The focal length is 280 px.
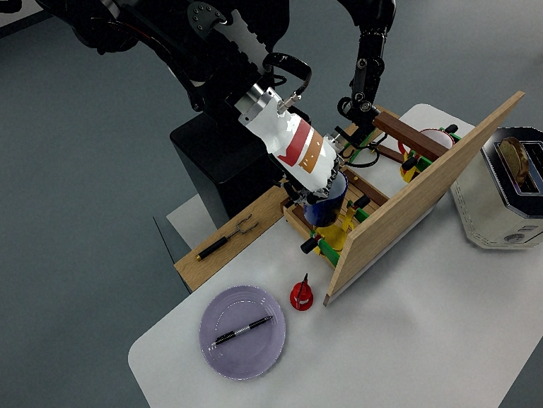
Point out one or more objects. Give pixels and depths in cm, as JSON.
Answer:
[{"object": "purple plate", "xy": [252, 357], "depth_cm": 62.4}, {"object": "fork", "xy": [201, 256], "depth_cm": 74.6}, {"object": "lamp", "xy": [301, 299], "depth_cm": 61.8}, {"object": "bread slice", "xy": [515, 159], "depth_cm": 60.8}, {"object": "holder", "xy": [409, 162], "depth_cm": 56.1}]

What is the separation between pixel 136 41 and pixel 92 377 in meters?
1.439

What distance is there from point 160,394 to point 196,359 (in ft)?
0.318

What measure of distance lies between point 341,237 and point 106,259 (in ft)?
4.880

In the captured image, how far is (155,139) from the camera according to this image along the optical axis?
2061 millimetres

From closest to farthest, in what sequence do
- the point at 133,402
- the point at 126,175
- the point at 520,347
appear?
the point at 520,347, the point at 133,402, the point at 126,175

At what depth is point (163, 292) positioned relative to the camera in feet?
4.746

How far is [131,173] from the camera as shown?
1897 millimetres

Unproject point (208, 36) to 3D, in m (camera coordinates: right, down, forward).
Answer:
(-0.062, -0.165, 0.276)

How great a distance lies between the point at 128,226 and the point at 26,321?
0.672 metres

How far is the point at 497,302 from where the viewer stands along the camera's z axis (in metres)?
0.658

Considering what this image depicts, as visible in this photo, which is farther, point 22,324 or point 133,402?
point 22,324

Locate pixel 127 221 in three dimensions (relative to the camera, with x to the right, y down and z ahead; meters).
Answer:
(-0.886, 0.105, 1.695)

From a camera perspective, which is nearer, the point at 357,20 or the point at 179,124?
the point at 357,20

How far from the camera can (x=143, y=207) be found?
1743 millimetres

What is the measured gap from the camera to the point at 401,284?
0.692 m

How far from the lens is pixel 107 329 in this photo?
136.9 centimetres

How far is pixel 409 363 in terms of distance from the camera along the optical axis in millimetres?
605
